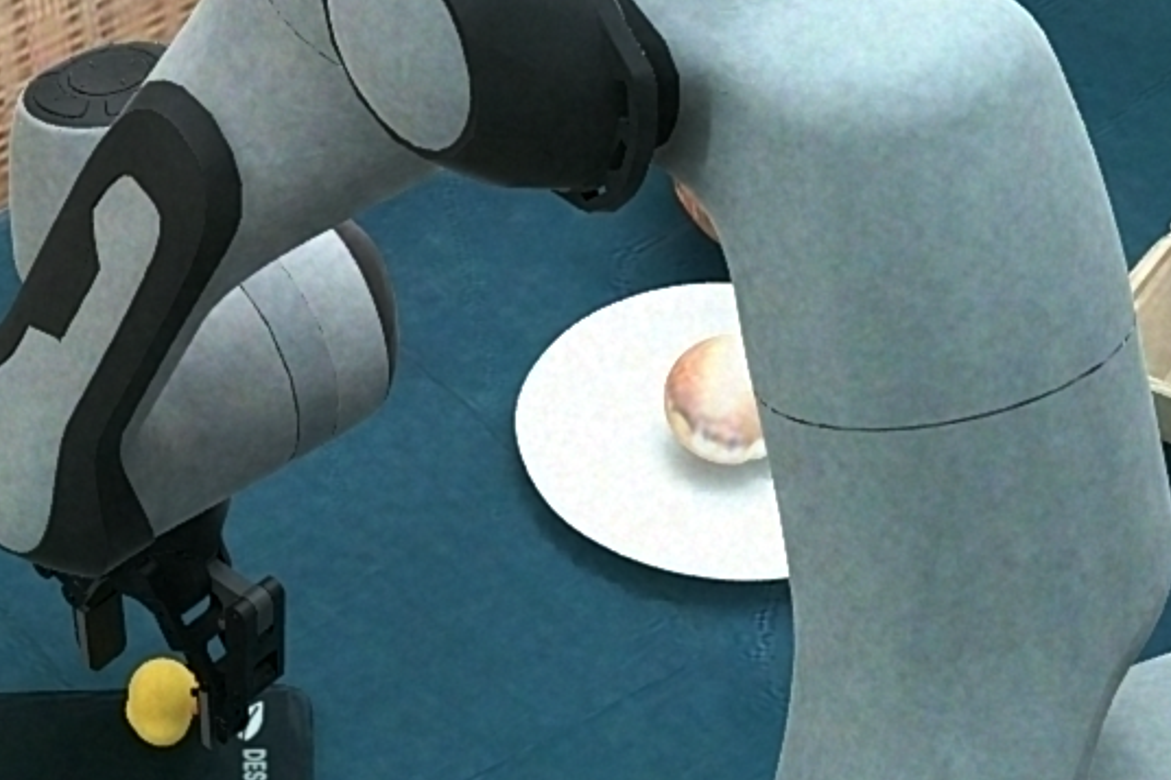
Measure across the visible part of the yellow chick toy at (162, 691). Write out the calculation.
Physical span ≈ 3.8 cm
Edge pixels: (162, 657), (162, 744)
Span in pixels = 744 - 657 = 87 px
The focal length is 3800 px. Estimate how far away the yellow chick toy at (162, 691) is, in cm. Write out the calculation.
Depth = focal length · physical span / span in pixels = 3800 · 3.8 / 87 = 166.0 cm
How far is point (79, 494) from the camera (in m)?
1.372
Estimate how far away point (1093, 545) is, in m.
1.052
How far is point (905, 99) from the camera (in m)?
1.014
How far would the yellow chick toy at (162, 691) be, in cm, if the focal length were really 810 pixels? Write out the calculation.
Depth = focal length · physical span / span in pixels = 810 · 3.8 / 87 = 35.4 cm
